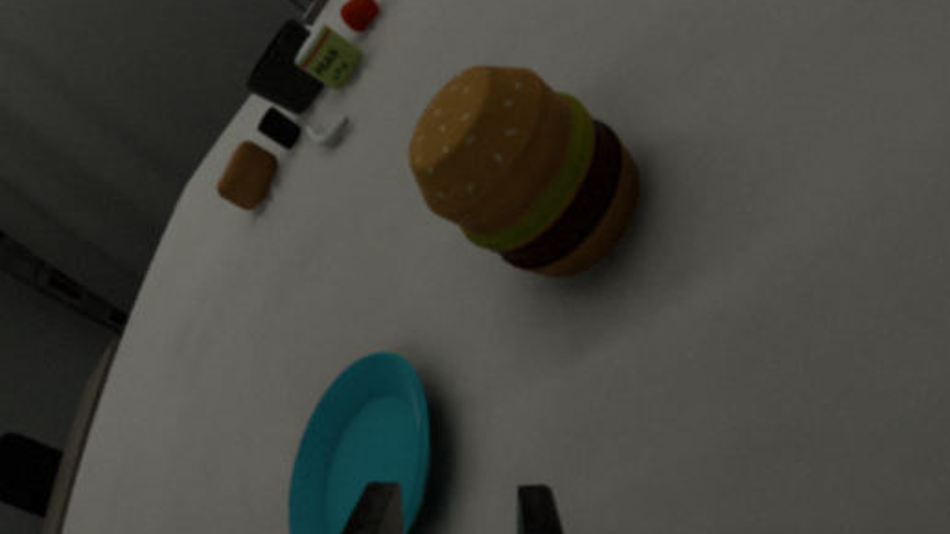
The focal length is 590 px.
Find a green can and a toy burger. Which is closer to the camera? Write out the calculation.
Green can: pixel (323, 50), depth ≈ 51.2 cm
Toy burger: pixel (525, 174), depth ≈ 15.2 cm
Comparison: 15.2 < 51.2
Answer: toy burger
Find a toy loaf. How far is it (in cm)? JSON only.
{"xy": [243, 186], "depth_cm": 54.7}
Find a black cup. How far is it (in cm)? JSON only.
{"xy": [289, 135], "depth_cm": 57.5}
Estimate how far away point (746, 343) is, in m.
0.12
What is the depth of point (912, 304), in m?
0.10
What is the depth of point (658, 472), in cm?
12.4
